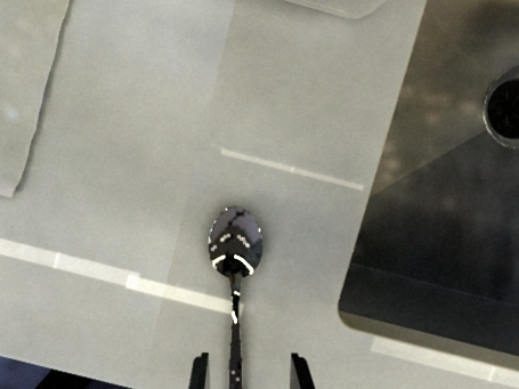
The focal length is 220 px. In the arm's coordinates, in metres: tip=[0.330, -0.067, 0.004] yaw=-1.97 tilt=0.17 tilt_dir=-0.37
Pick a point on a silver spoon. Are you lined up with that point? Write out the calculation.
Silver spoon: at (232, 257)
Going straight down, the gripper lands at: (245, 300)
Error right in the image ~ -0.010 m
Error up in the image ~ 0.033 m
Image right, in the arm's axes = (cos(yaw), sin(yaw)) = (cos(-1.97), sin(-1.97)) = (-0.389, -0.921)
Image up, in the arm's axes = (-sin(yaw), cos(yaw)) = (0.921, -0.389)
Move = error right * image right + error up * image up = -0.010 * (-0.389, -0.921) + 0.033 * (0.921, -0.389) = (0.034, -0.004) m
Target = tip + move = (0.330, -0.067) + (0.034, -0.004) = (0.364, -0.071) m
Distance to move = sqrt(0.034**2 + (-0.004)**2) = 0.034 m
Lined up (within 0.02 m)? 0.034 >= 0.02, so no
